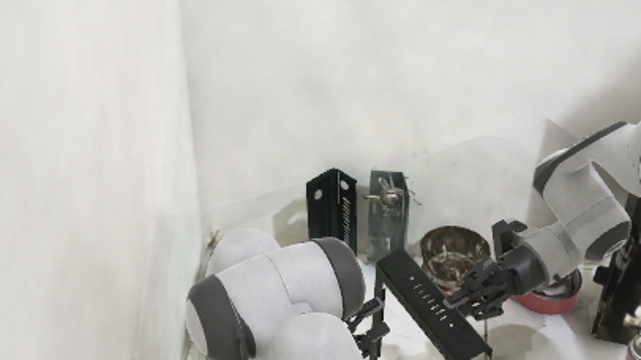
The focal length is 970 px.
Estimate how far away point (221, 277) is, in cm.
112.0
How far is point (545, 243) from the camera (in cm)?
161.7
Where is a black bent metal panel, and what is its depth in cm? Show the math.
Location: (321, 215)
Opposite edges: (307, 212), (356, 212)
Size in pixels = 356 - 307 = 49 px
Physical size ≈ 10.3 cm
Depth = focal length * physical size / size in pixels = 970 * 10.3 / 49 = 203.9 cm
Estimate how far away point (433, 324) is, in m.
1.573
